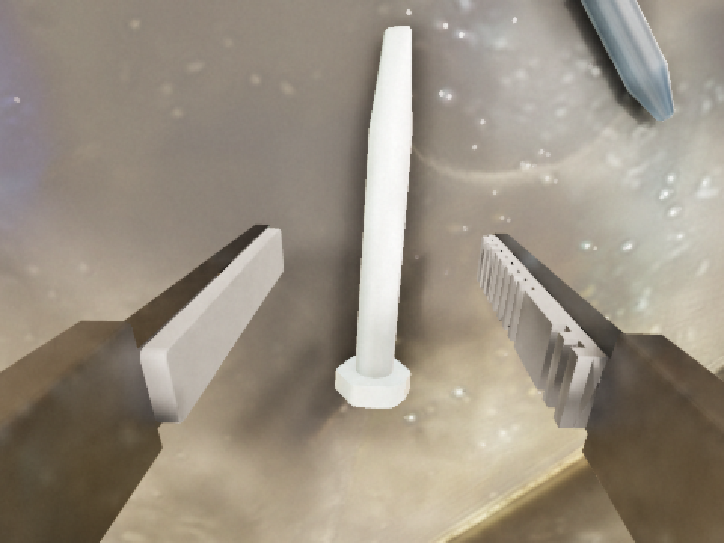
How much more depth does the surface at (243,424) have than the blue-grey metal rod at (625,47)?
Around 7.4cm
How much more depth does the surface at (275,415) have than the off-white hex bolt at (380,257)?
Around 4.9cm
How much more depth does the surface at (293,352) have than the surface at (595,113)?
Around 4.1cm
